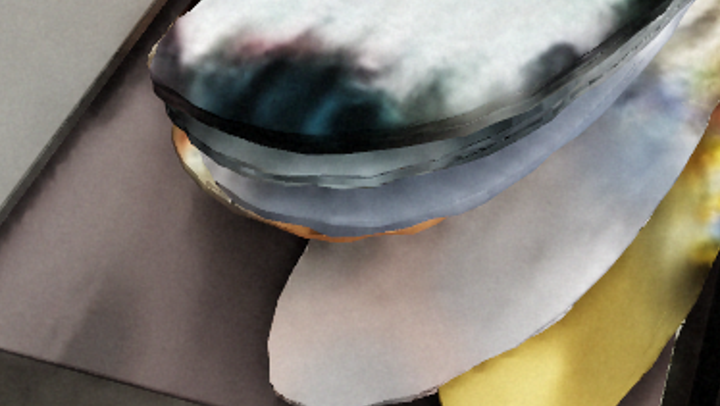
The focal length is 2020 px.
What distance is the spot at pixel 588,52 from the camera at? Use millimetres. Number only. 743
What's the depth to the spot at pixel 368,272? Use millimetres. Number only. 829
Checking: how far is the spot at pixel 674,49 from my camera right now? Use millimetres. Number only. 867
